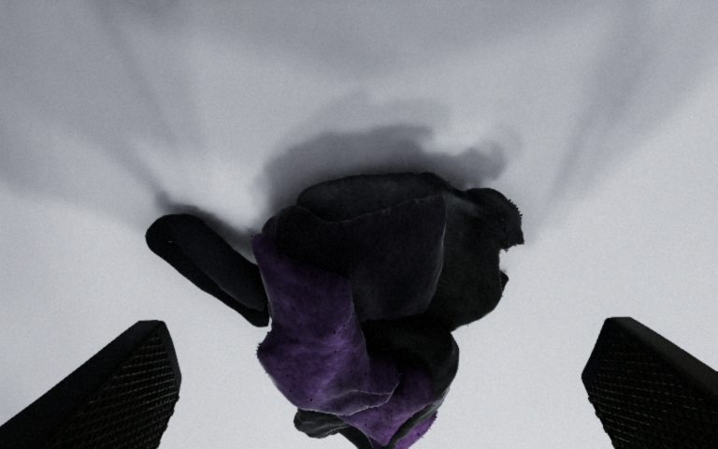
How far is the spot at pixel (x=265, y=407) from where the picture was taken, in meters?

0.165 m

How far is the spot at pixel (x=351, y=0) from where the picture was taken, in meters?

0.074 m

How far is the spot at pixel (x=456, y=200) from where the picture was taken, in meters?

0.086 m

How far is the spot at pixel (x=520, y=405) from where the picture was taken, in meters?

0.164 m

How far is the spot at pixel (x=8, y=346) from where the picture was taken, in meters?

0.140 m

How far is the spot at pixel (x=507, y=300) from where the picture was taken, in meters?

0.125 m

